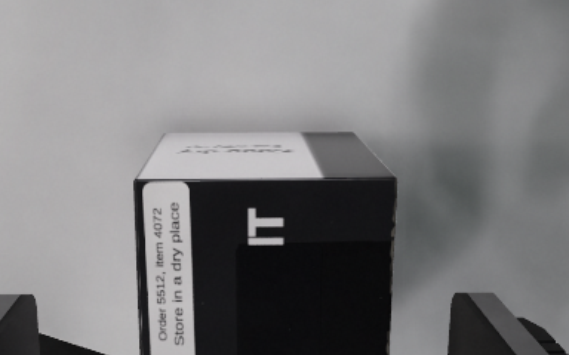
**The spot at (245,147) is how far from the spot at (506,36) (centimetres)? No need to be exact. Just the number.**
7

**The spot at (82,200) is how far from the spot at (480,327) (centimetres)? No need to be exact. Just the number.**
10

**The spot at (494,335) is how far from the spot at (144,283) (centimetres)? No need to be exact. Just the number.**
6

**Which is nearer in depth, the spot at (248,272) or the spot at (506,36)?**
spot at (248,272)

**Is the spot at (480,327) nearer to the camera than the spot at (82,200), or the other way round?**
spot at (480,327)

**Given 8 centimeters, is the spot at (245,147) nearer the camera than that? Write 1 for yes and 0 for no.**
0

